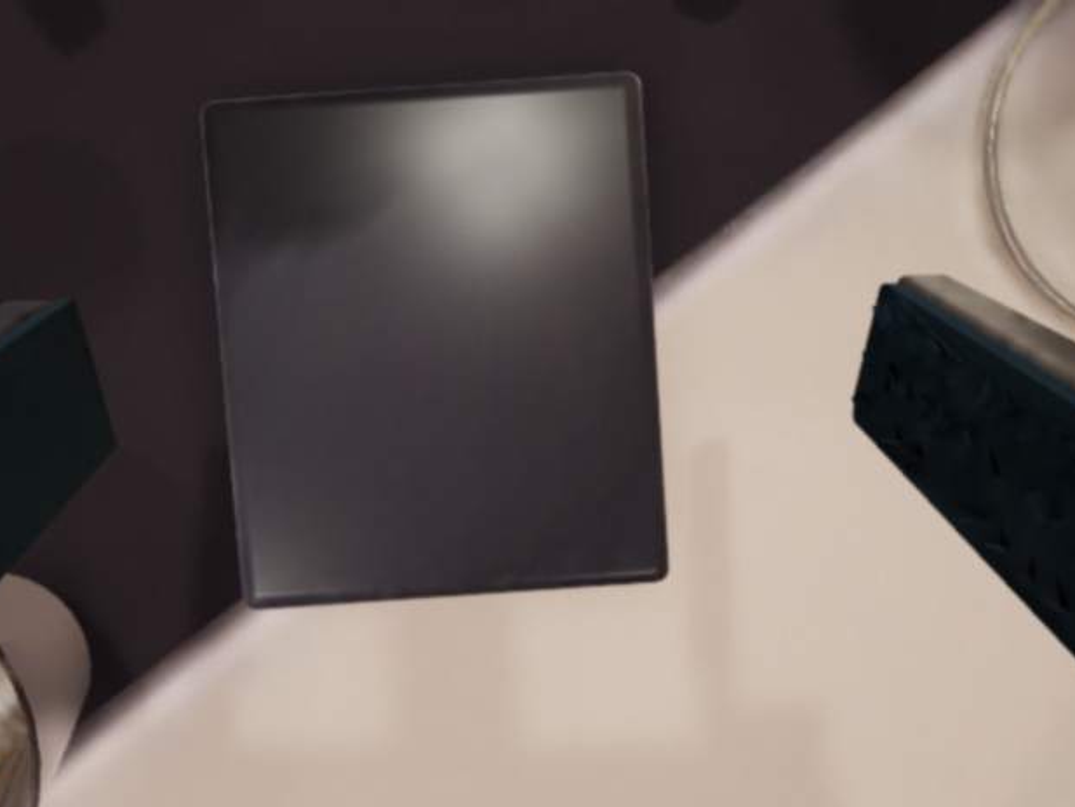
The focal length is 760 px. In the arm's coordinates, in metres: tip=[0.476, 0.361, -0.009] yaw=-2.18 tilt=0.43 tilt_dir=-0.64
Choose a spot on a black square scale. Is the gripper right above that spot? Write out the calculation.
Black square scale: at (366, 272)
Going straight down, the gripper lands at: (478, 370)
Error right in the image: about -0.022 m
Error up in the image: about 0.020 m
Image right, in the arm's axes = (cos(yaw), sin(yaw)) = (cos(-2.18), sin(-2.18)) = (-0.572, -0.820)
Image up, in the arm's axes = (-sin(yaw), cos(yaw)) = (0.820, -0.572)
Move = error right * image right + error up * image up = -0.022 * (-0.572, -0.820) + 0.020 * (0.820, -0.572) = (0.029, 0.007) m
New position = tip + move = (0.476, 0.361) + (0.029, 0.007) = (0.505, 0.368) m
Length of the move = sqrt(0.029^2 + 0.007^2) = 0.030 m
Lined up (within 0.02 m)? 0.030 >= 0.02, so no
